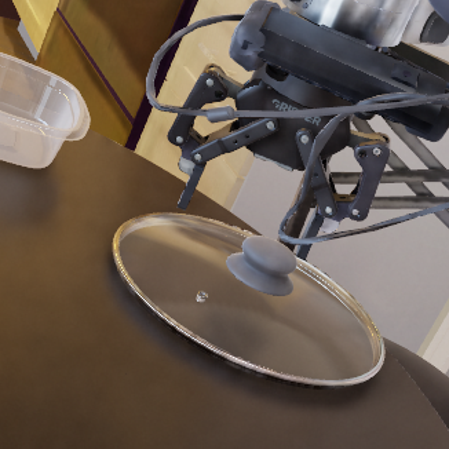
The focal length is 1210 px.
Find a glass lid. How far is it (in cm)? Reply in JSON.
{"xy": [233, 273], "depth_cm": 109.1}
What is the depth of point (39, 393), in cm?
87.5
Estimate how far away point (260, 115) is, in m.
0.662
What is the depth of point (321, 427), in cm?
97.8
